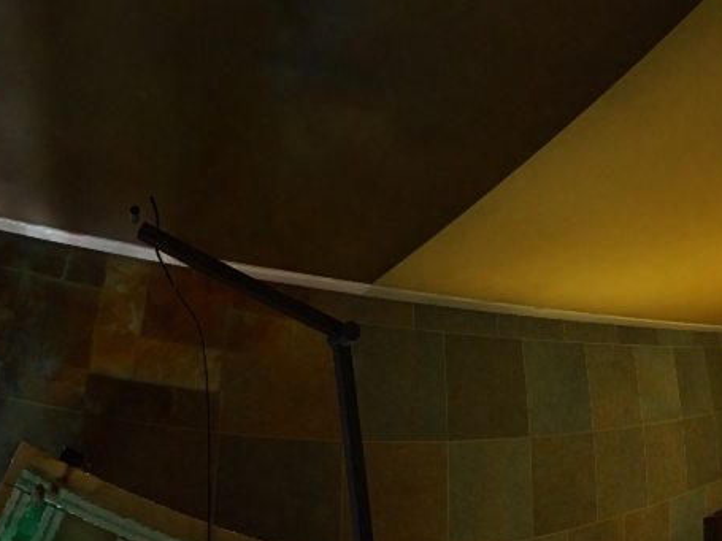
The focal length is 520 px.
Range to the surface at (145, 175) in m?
1.32 m.
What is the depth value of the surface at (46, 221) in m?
1.56 m.
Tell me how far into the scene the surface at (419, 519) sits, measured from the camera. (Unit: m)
1.94 m.
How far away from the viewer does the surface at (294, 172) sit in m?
1.34 m.
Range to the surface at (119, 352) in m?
1.67 m.
